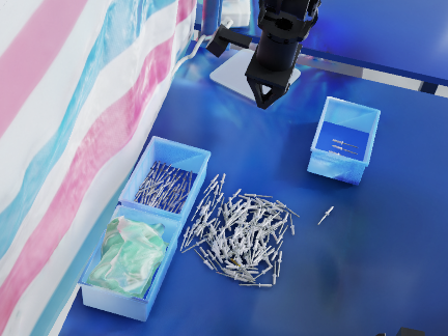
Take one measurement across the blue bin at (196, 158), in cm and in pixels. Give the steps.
Real size ~ 10.1 cm
Opposite edges: (136, 165), (196, 195)
Apparent size = sqrt((196 - 136)**2 + (195 - 165)**2) = 67 px
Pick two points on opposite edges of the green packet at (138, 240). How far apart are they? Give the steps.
Real size ~ 7.8 cm
Opposite edges: (103, 239), (162, 241)
Apparent size = sqrt((162 - 103)**2 + (241 - 239)**2) = 59 px
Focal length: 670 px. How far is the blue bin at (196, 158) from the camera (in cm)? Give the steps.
Depth = focal length * real size / apparent size = 670 * 10.1 / 67 = 101.0 cm
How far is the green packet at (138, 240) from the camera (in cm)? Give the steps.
Depth = focal length * real size / apparent size = 670 * 7.8 / 59 = 88.6 cm
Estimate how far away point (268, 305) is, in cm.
92.5
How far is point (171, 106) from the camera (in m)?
1.164
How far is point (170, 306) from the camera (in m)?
0.904
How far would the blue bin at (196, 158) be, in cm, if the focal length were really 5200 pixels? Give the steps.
Depth = focal length * real size / apparent size = 5200 * 10.1 / 67 = 783.9 cm
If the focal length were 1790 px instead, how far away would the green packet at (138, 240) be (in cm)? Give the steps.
Depth = focal length * real size / apparent size = 1790 * 7.8 / 59 = 236.6 cm
